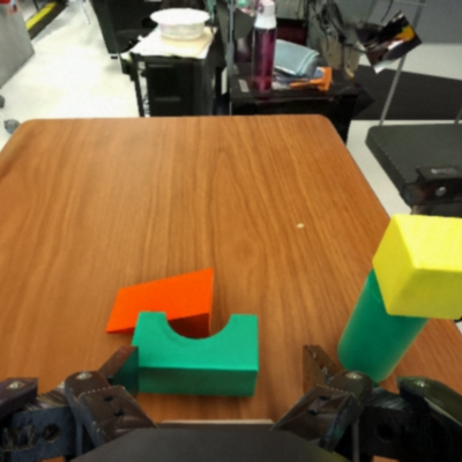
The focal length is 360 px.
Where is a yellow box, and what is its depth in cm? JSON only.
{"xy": [446, 253], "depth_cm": 12.9}
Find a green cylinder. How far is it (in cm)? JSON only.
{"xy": [392, 337], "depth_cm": 15.7}
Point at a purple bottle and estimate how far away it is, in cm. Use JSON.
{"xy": [260, 42], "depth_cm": 110.0}
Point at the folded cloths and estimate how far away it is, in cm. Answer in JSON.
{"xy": [298, 64], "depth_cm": 122.1}
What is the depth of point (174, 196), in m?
0.297
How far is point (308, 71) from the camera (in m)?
1.232
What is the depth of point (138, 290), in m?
0.217
